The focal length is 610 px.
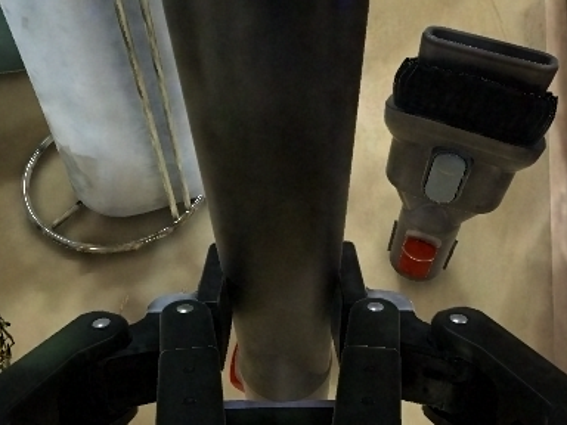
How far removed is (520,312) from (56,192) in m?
0.30

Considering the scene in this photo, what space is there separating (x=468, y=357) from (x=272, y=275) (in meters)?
0.05

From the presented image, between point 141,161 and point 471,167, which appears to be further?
point 141,161

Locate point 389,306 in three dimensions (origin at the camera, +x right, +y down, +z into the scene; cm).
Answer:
(2.5, 2.2, 14.6)

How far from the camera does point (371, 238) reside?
15.37 inches

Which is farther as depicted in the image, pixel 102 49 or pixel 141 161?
pixel 141 161

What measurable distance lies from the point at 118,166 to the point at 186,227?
0.214 ft

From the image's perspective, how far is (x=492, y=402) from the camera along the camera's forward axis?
140mm

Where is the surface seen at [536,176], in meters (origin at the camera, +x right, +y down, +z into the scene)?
(0.174, -0.025, 0.421)

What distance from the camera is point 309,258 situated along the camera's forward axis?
0.15m

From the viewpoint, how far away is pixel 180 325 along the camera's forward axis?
0.14m

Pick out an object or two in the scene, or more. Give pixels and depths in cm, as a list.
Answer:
- grey gadget [471, 155]: 27.7 cm
- wire stand [191, 211]: 39.3 cm

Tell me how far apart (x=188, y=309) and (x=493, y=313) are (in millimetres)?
262

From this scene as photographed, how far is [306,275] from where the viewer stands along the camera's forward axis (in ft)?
0.50

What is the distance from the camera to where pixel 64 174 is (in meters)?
0.42

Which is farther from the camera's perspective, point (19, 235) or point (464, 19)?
point (464, 19)

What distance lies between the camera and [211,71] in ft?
0.34

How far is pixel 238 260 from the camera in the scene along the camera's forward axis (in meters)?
0.15
